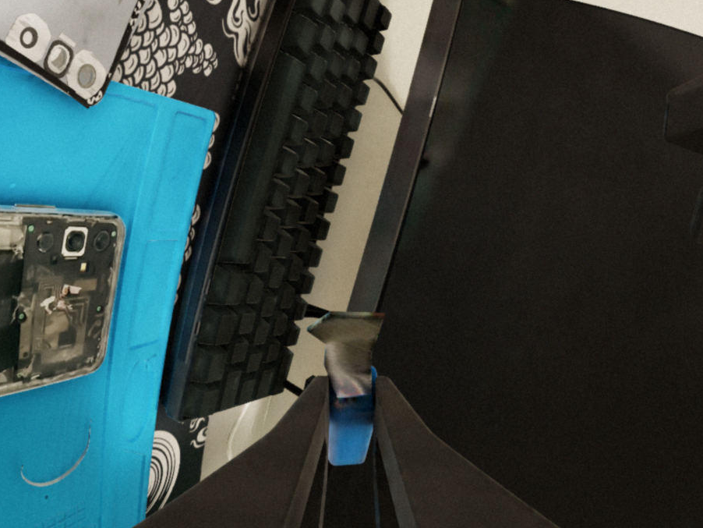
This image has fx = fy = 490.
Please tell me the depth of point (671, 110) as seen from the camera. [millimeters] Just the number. 99
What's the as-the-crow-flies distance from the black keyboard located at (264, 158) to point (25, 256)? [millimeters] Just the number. 134
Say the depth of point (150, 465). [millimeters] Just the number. 281
